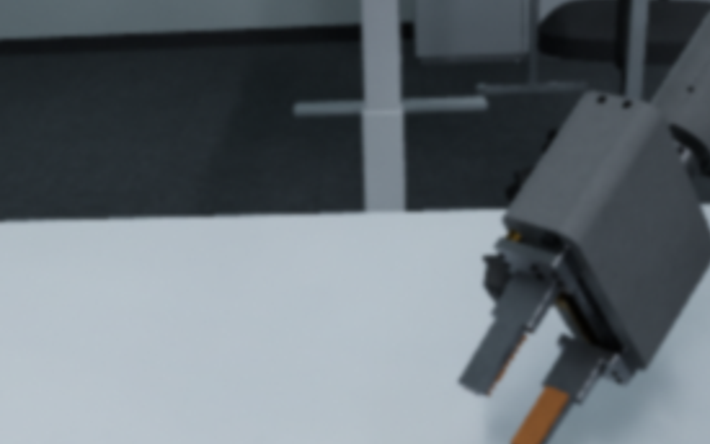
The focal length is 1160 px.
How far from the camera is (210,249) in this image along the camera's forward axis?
102.7 cm

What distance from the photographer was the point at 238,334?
0.877 metres

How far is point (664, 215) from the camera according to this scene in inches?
24.18

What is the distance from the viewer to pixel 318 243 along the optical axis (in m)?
1.029

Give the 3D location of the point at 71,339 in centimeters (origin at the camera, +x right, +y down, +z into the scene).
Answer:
(-22.0, 9.1, 87.8)

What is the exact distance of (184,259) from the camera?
1.008m

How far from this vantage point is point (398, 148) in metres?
2.569

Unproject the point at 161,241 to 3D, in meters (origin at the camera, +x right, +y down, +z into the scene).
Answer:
(-0.177, 0.018, 1.047)

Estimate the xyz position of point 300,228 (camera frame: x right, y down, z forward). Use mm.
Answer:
(-51, 6, 1063)

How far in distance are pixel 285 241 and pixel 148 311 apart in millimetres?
166

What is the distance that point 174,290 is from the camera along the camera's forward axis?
37.47 inches

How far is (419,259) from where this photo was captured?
991 mm

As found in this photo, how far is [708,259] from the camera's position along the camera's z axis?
664 mm
